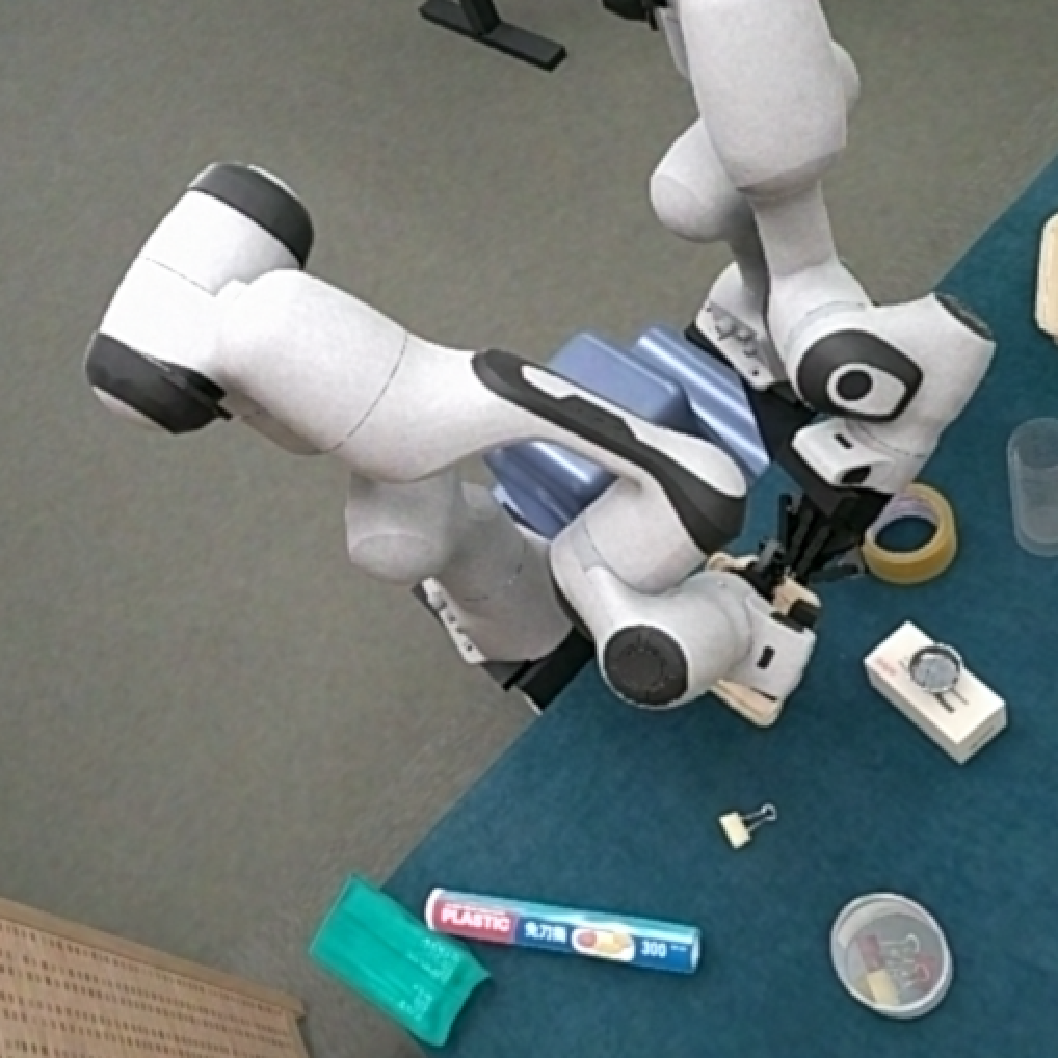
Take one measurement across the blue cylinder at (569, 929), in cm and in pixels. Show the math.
Physical span ~ 29.3 cm
Edge pixels: (428, 907), (700, 951)
Span in pixels = sqrt((700 - 428)**2 + (951 - 907)**2) = 276 px
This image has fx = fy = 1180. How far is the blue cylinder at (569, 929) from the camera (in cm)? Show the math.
Distance from the camera = focal length * physical span / span in pixels = 1180 * 29.3 / 276 = 125.3 cm
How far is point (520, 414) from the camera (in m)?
0.864
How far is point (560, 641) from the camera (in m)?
1.411
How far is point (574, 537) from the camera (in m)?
0.965
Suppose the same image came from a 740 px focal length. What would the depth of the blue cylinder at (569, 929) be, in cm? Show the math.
Distance from the camera = focal length * physical span / span in pixels = 740 * 29.3 / 276 = 78.6 cm
